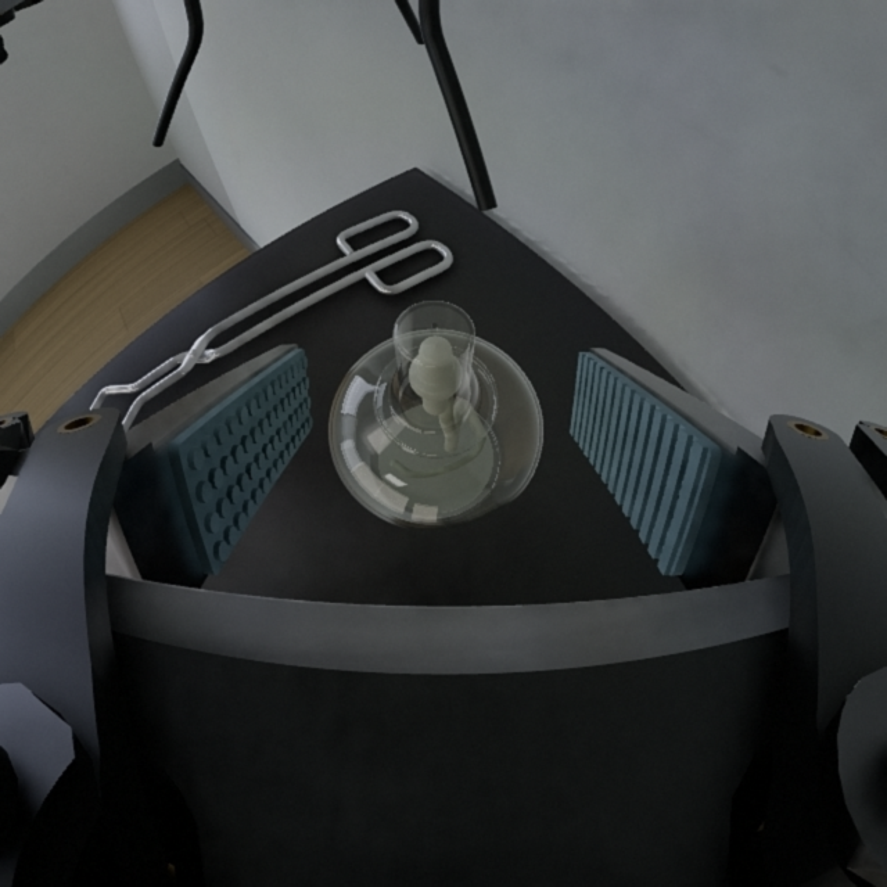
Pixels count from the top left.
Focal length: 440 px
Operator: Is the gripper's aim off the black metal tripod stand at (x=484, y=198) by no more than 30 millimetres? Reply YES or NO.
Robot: NO
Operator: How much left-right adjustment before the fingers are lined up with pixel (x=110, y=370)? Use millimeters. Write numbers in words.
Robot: Two hundred thirty-eight millimetres to the left
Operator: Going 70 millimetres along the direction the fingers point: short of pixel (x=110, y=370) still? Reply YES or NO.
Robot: YES
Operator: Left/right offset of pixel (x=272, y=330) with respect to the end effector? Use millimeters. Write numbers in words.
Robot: One hundred seven millimetres to the left
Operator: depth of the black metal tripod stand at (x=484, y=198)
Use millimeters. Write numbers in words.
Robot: One hundred ten millimetres
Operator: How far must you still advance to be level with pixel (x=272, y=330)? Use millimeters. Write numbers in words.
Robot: One hundred fifty-seven millimetres
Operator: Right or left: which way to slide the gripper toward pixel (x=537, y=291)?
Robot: Right
